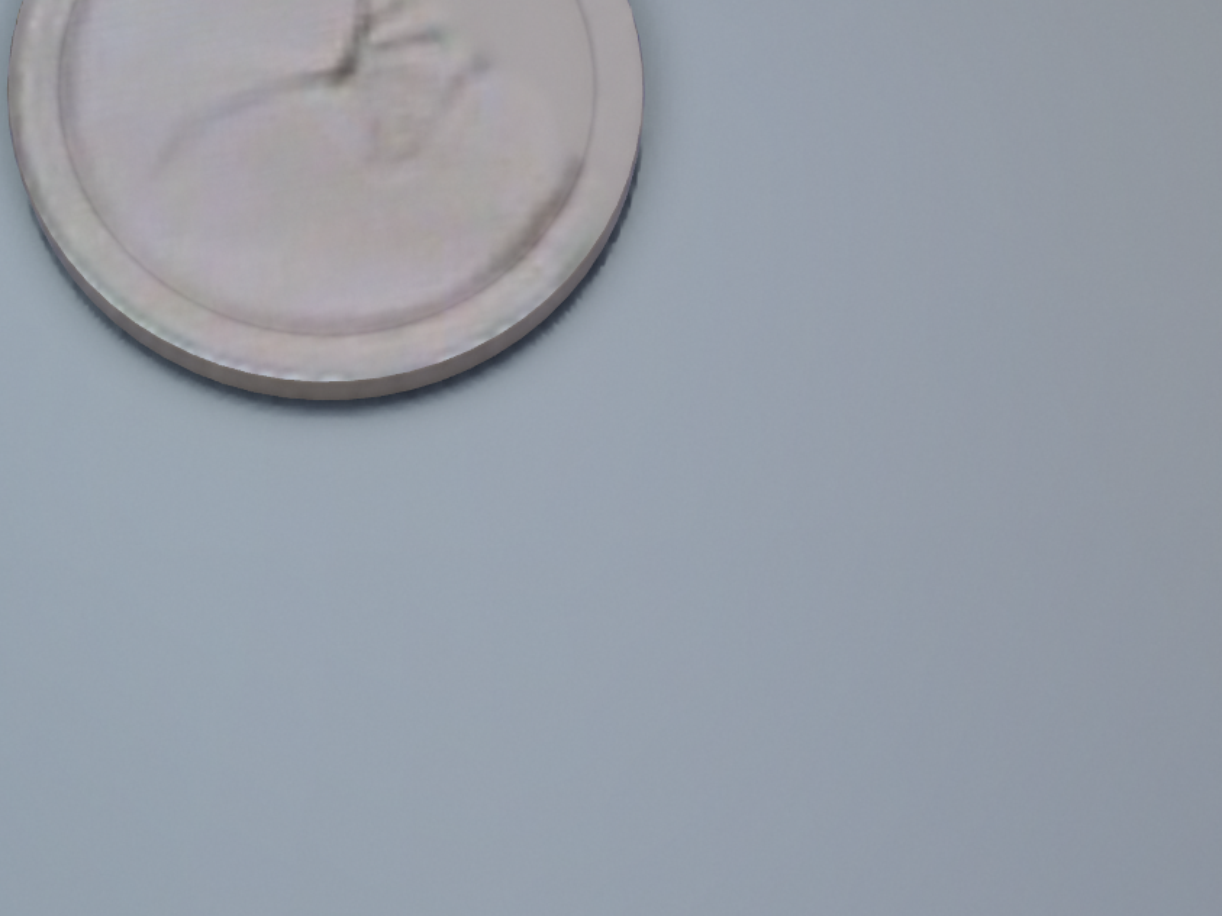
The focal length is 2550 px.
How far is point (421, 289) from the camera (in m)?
0.31
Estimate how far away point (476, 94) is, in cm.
31.9
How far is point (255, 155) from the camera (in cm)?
31.4
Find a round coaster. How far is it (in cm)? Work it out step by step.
Position in the image: (239, 116)
Opposite edges: (7, 101), (645, 101)
Size in pixels = 645 − 7 = 638 px
Physical size ≈ 7.8 cm
Distance = focal length × physical size / size in pixels = 2550 × 7.8 / 638 = 31.2 cm
